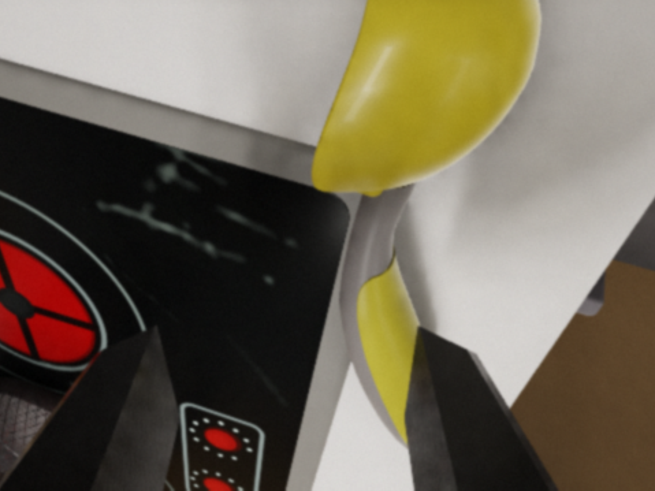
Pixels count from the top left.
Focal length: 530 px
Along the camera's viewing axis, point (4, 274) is one hundred seventy-two millimetres out.
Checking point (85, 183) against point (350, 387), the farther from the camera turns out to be point (350, 387).
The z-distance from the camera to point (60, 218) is one hundred forty-eight millimetres.
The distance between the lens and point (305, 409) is one hundred seventy-four millimetres.
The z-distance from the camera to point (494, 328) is one hundred thirty-four millimetres.
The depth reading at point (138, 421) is seventy-nine millimetres.
